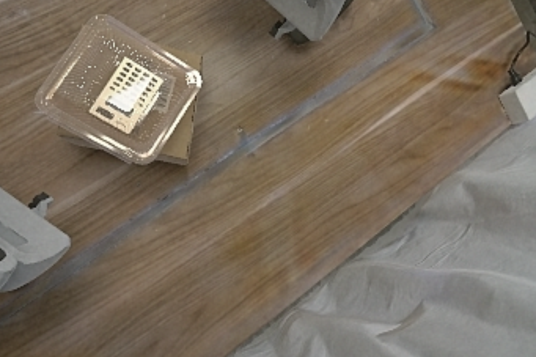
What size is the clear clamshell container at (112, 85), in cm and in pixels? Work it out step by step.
Real size ≈ 14.4 cm
Edges: (86, 141), (149, 40)
Apparent size = √((149 - 86)² + (141 - 40)²) = 119 px
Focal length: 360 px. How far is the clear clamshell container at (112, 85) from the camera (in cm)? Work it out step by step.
Depth = focal length × real size / apparent size = 360 × 14.4 / 119 = 43.6 cm
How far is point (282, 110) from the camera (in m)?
0.638
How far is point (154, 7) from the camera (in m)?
0.578
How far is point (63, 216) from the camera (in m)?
0.536
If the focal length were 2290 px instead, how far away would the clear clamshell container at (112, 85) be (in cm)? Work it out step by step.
Depth = focal length × real size / apparent size = 2290 × 14.4 / 119 = 277.1 cm
